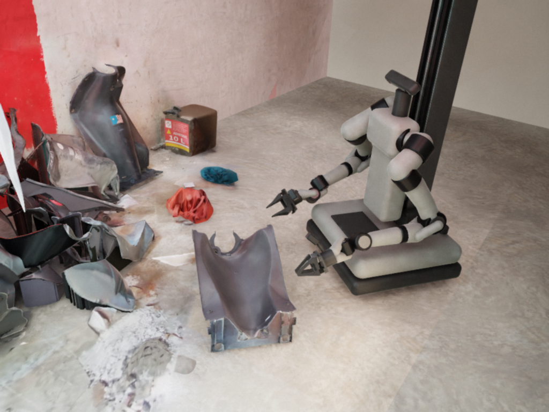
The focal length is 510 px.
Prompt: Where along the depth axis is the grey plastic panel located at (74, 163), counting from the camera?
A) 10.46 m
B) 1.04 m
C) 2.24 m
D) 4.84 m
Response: C

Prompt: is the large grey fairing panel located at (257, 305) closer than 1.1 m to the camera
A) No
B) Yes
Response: A

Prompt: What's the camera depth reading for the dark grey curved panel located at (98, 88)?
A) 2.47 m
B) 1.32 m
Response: A

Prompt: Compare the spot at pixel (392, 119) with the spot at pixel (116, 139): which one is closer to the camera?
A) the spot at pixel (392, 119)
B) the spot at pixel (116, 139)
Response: A

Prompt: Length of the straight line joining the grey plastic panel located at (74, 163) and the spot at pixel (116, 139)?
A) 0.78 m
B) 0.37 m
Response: B

